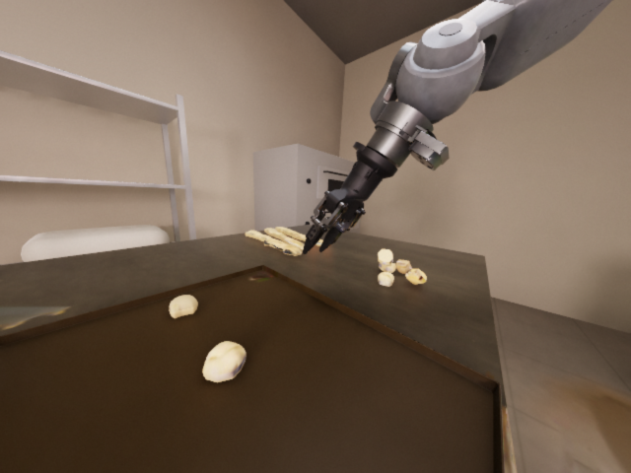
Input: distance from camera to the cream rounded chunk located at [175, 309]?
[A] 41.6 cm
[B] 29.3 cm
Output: B
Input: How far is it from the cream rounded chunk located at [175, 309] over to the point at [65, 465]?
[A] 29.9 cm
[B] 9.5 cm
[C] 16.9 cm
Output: C
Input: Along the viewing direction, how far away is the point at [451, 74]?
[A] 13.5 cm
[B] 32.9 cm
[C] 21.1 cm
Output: C
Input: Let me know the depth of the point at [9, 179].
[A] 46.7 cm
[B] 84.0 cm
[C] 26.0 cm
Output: B
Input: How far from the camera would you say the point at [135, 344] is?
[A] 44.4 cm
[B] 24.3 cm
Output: B
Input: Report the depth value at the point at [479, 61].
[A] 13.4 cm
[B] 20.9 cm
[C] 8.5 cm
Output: B
